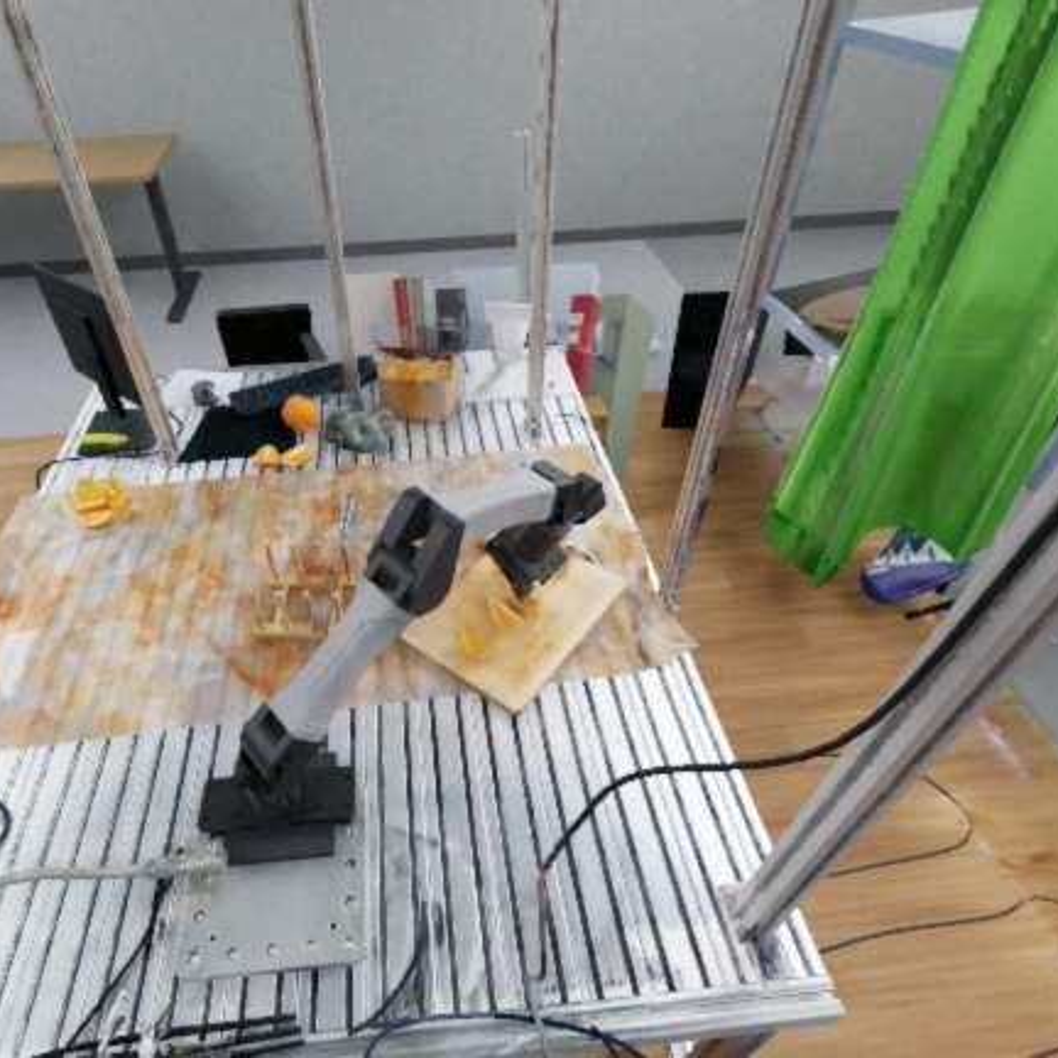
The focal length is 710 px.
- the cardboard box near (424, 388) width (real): 19 cm
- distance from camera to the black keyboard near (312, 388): 170 cm
